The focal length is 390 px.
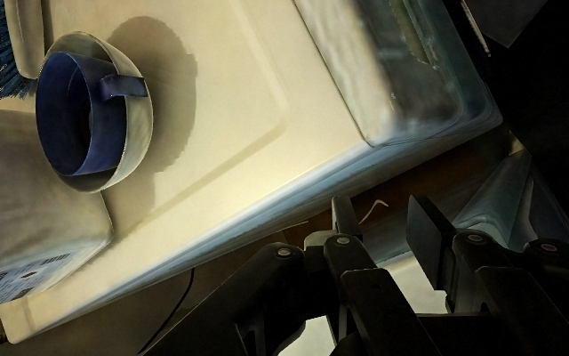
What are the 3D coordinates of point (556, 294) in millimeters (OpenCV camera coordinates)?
(76, 32, 109)

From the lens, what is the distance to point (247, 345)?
0.100 meters

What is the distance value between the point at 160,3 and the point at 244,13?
0.099 metres

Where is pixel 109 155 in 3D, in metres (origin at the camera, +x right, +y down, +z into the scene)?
(-0.148, -0.019, 0.335)

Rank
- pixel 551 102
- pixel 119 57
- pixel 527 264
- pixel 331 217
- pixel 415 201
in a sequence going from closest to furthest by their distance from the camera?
pixel 527 264
pixel 415 201
pixel 119 57
pixel 551 102
pixel 331 217

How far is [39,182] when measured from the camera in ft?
1.227

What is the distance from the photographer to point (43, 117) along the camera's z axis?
1.226 feet

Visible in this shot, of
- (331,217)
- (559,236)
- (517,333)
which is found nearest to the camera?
(517,333)

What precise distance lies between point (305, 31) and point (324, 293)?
0.692 feet

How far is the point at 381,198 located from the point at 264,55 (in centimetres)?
110.3

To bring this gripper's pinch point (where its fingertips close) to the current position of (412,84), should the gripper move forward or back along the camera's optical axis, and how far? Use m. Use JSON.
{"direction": "forward", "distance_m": 0.115}

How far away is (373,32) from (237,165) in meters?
0.144

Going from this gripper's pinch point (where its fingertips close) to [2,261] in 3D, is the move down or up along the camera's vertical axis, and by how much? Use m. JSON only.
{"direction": "down", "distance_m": 0.053}

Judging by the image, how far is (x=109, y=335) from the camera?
97.8 centimetres

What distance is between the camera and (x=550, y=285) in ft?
0.358

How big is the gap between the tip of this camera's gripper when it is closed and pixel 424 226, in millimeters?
25

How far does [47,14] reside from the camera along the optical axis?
448 mm

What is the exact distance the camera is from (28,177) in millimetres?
367

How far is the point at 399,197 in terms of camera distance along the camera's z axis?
130.0 cm

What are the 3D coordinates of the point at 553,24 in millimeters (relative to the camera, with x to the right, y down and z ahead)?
(700, -399, 1026)

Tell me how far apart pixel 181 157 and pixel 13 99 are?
31.0 centimetres

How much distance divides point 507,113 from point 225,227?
1042 mm

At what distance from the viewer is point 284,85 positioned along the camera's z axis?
0.956 ft

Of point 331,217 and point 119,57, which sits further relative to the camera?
point 331,217

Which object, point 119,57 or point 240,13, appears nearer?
point 240,13

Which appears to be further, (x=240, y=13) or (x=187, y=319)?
(x=240, y=13)

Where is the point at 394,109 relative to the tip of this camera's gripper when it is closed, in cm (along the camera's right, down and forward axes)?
(3.2, -6.1, 8.9)
